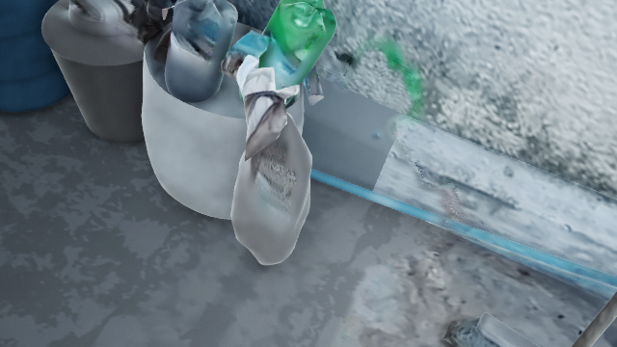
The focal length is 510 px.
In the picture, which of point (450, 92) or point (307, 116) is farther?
point (307, 116)

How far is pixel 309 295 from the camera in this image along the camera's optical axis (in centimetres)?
89.6

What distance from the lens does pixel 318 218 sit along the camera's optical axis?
99.8 centimetres

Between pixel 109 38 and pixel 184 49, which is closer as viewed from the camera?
pixel 184 49

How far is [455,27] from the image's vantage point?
2.678ft

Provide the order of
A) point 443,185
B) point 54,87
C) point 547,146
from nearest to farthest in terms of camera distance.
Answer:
point 547,146 < point 443,185 < point 54,87

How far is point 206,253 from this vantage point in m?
0.92

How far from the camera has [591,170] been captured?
869 mm

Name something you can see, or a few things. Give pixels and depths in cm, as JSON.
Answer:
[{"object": "grey-brown bag", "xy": [280, 146], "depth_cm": 64.8}]

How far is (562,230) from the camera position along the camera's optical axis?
90.1 centimetres

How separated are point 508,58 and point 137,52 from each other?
61.8 centimetres

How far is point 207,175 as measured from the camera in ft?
2.79

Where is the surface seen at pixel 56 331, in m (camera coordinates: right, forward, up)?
(-0.398, 0.808, -0.249)

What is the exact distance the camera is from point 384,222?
100.9 centimetres

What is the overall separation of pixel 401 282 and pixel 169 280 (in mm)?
413

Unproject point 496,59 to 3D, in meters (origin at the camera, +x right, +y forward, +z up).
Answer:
(0.301, 0.820, 0.183)

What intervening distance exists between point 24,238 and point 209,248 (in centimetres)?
32.1

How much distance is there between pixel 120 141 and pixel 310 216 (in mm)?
421
